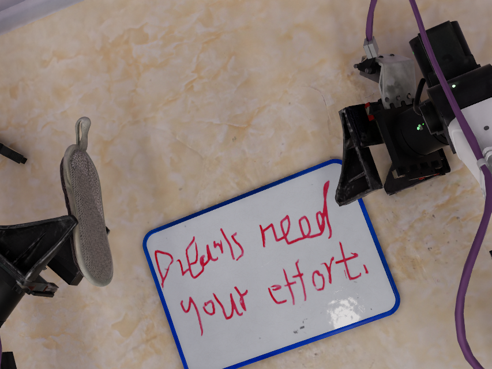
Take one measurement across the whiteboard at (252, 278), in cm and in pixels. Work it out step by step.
Physical size ≈ 30.2 cm
Opposite edges: (164, 312), (375, 231)
Size in the image = √((375 − 164)² + (312 − 231)²) = 226 px
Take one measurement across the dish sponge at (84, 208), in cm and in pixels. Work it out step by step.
Physical size ≈ 15.7 cm
Opposite edges: (74, 144), (97, 286)
Size in the image = √((97 − 74)² + (286 − 144)²) = 144 px
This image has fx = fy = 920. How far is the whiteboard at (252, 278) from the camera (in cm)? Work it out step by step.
Distance from the camera = focal length × physical size / size in the image = 920 × 30.2 / 226 = 122.9 cm
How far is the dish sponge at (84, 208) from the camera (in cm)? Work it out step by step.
Distance from the camera = focal length × physical size / size in the image = 920 × 15.7 / 144 = 100.3 cm
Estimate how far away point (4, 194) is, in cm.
133.5
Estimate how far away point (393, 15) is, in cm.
120.1
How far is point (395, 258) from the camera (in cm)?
118.0
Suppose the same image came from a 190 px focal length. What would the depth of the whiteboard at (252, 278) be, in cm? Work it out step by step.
Distance from the camera = focal length × physical size / size in the image = 190 × 30.2 / 226 = 25.4 cm
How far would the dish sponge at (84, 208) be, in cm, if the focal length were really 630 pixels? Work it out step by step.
Distance from the camera = focal length × physical size / size in the image = 630 × 15.7 / 144 = 68.7 cm
